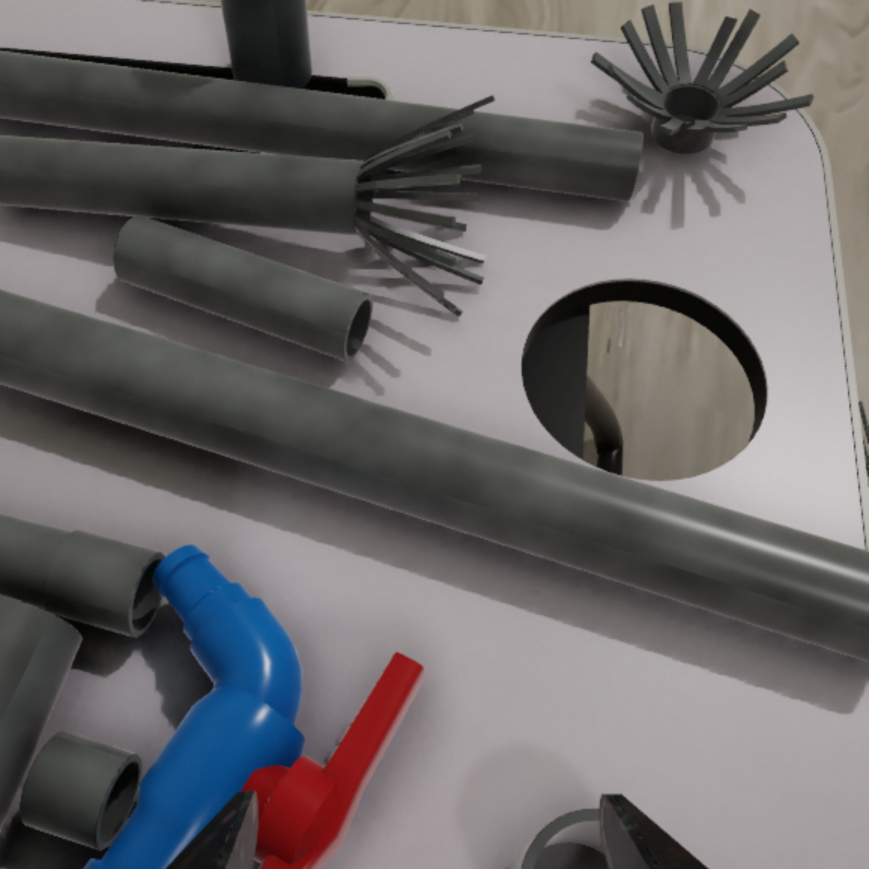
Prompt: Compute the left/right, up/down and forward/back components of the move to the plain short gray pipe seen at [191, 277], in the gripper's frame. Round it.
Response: left: 0.06 m; up: 0.07 m; forward: 0.16 m

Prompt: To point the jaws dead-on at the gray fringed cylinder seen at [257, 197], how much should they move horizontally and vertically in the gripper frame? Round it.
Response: left: 0.05 m; up: 0.09 m

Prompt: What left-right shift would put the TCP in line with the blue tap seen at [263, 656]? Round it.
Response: left: 0.03 m

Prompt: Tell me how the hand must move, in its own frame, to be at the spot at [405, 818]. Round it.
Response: left: 0.00 m; down: 0.05 m; forward: 0.08 m

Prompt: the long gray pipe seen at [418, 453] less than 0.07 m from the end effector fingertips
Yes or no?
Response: no

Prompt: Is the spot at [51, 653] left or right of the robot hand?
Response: left

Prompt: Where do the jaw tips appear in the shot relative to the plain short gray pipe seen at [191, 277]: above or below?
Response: below

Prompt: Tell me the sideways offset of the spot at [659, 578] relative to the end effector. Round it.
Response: right: 0.06 m

